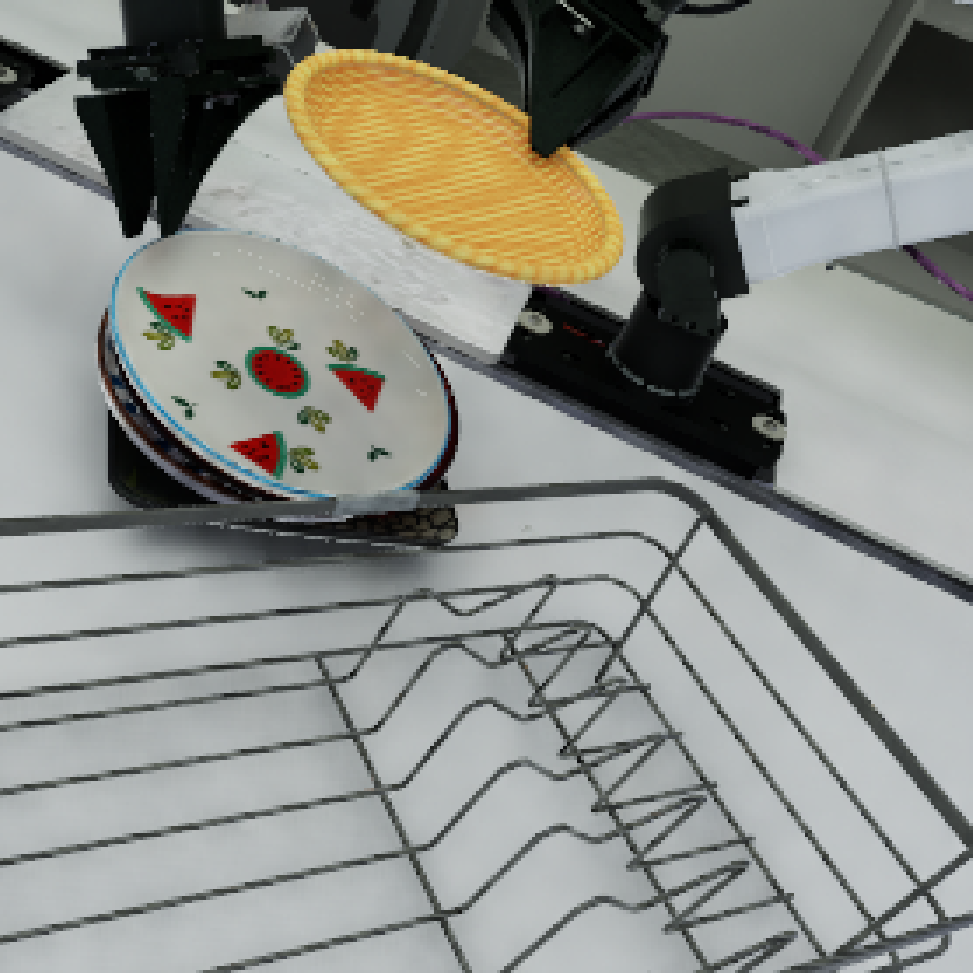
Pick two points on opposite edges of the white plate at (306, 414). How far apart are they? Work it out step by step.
Real size ~ 20.2 cm
Opposite edges: (112, 283), (444, 449)
Size in the image = sqrt((444 - 112)**2 + (449 - 283)**2) = 371 px
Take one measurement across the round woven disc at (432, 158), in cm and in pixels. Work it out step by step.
Real size ~ 17.6 cm
Opposite edges: (295, 66), (604, 273)
Size in the image = sqrt((604 - 295)**2 + (273 - 66)**2) = 372 px
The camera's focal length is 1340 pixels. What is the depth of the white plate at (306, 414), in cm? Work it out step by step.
Distance from the camera = focal length * real size / size in the image = 1340 * 20.2 / 371 = 73.0 cm
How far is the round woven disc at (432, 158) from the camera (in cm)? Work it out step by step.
Distance from the camera = focal length * real size / size in the image = 1340 * 17.6 / 372 = 63.4 cm
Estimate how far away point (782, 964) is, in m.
0.599
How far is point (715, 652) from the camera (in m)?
0.757
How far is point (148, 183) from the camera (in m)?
0.747
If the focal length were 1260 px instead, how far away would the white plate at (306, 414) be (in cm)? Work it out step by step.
Distance from the camera = focal length * real size / size in the image = 1260 * 20.2 / 371 = 68.6 cm
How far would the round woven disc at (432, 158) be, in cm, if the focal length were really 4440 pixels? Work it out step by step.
Distance from the camera = focal length * real size / size in the image = 4440 * 17.6 / 372 = 210.1 cm
